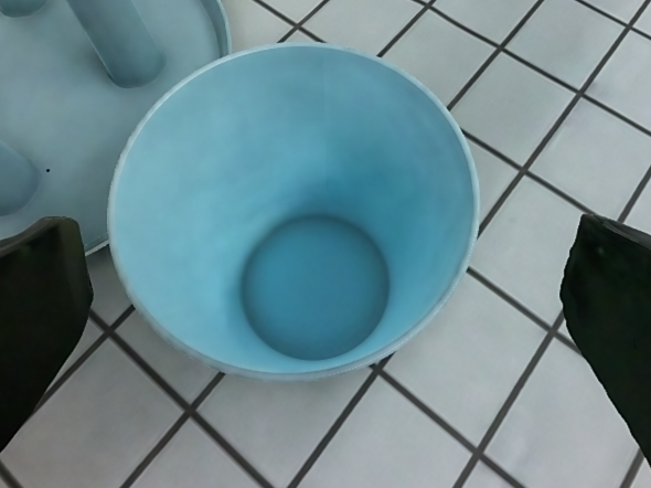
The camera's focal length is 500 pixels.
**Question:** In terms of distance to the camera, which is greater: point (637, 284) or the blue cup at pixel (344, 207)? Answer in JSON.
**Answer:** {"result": "blue cup at pixel (344, 207)"}

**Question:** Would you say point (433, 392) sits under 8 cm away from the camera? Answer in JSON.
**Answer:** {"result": false}

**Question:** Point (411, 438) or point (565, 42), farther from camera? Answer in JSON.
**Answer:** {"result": "point (565, 42)"}

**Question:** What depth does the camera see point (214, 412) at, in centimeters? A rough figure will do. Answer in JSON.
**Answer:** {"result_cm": 17}

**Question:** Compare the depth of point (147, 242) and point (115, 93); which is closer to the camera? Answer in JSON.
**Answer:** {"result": "point (147, 242)"}

